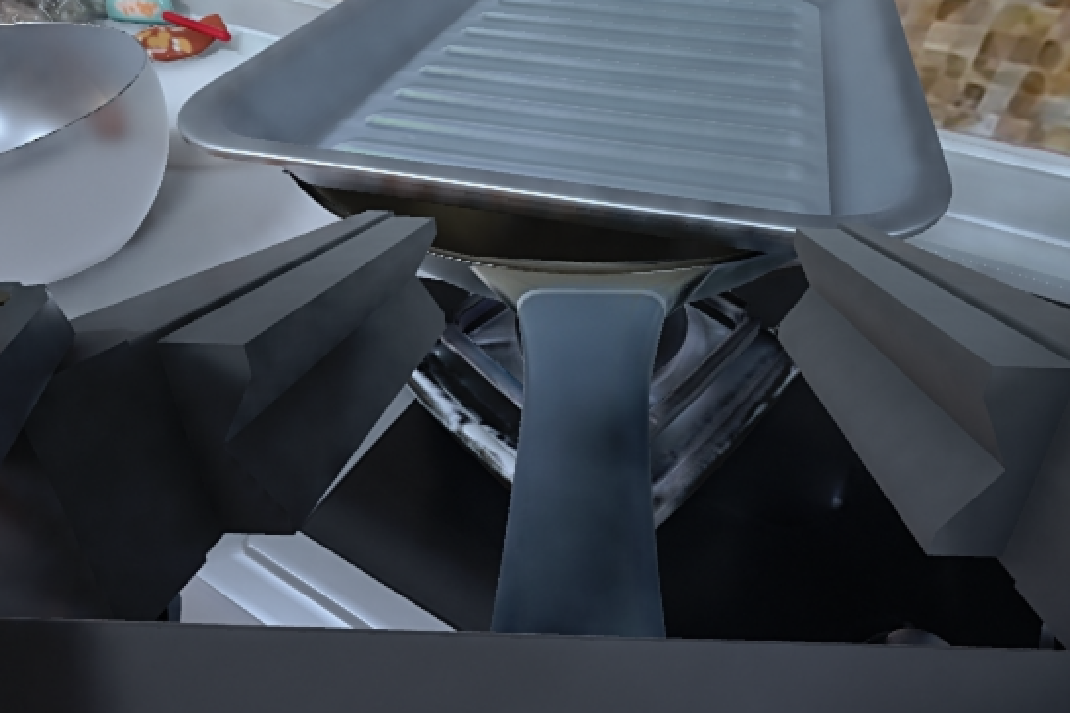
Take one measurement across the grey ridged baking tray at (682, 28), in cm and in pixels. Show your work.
Real span ≈ 29.5 cm
Edge pixels: (246, 59), (926, 104)
Span in the image = √((926 - 246)² + (104 - 59)²) = 681 px
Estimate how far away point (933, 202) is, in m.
0.177
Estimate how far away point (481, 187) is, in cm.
18.3
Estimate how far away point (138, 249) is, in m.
0.480
